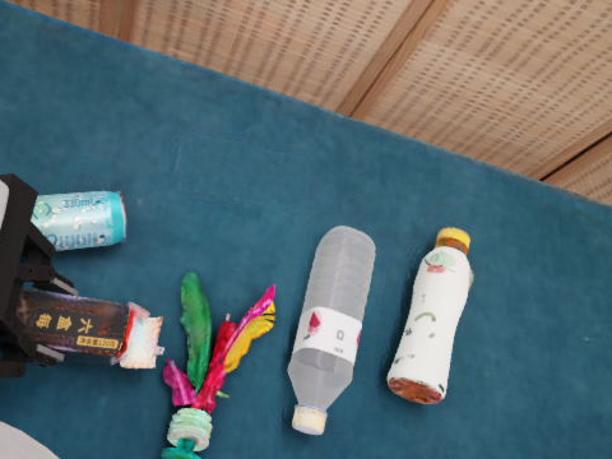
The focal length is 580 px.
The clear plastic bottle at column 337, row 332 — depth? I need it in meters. 0.602
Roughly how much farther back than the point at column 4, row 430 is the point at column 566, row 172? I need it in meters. 1.197
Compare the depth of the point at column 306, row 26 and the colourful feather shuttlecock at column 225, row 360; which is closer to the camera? colourful feather shuttlecock at column 225, row 360
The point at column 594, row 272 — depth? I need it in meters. 0.867
